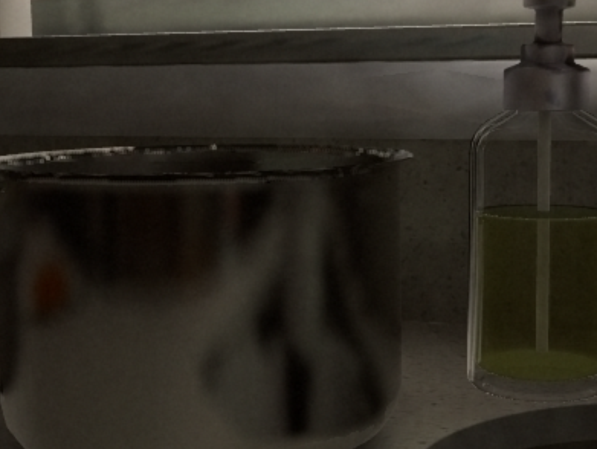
1. Measure how much further back the soap dispenser bottle at (550,292) is relative to the metal pot at (187,361). (Unit: centimetres)
9.8 cm
2. Measure how much further back the soap dispenser pump at (536,77) is relative to the point at (179,228). (Unit: centimetres)
10.7 cm
3. Give the depth of the point at (35,254) relative to the camera. (Unit: centimetres)
37.5 cm
